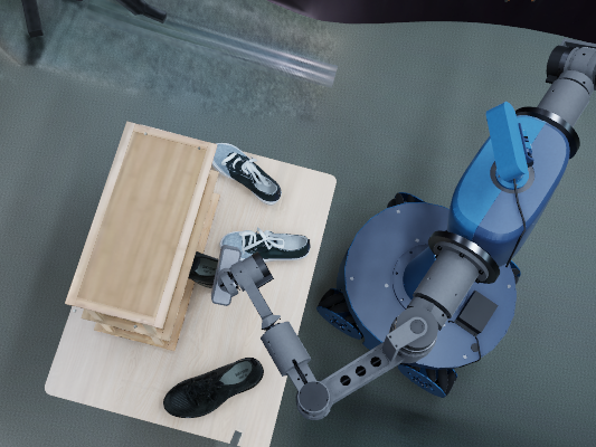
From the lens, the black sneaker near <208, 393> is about 1.96 metres away.
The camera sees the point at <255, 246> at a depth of 2.11 metres.
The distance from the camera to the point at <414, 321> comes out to 1.53 metres.
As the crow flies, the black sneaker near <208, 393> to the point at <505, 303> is 1.07 metres.
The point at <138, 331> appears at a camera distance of 1.89 metres.
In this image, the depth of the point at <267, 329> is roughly 1.61 metres.
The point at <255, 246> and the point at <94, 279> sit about 0.52 metres from each other.
